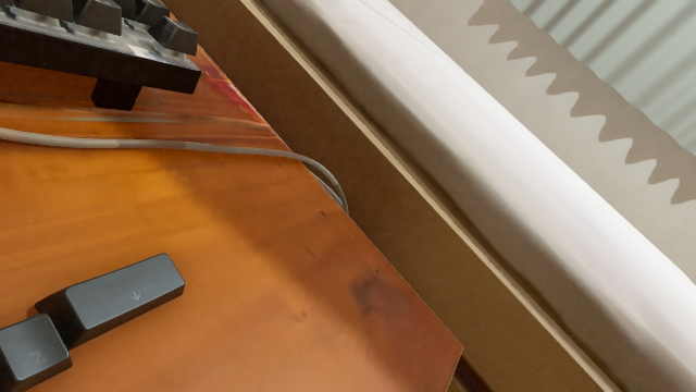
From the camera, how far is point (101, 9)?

16.0 centimeters

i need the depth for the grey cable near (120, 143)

17.8 centimeters

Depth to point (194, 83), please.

20.8 centimeters

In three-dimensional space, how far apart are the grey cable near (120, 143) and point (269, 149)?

9.8 centimeters

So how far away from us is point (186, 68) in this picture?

20.0 centimeters

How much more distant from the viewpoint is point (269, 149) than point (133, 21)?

5.4 centimeters

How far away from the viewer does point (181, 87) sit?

20.4 centimeters

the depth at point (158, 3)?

20.8 centimeters

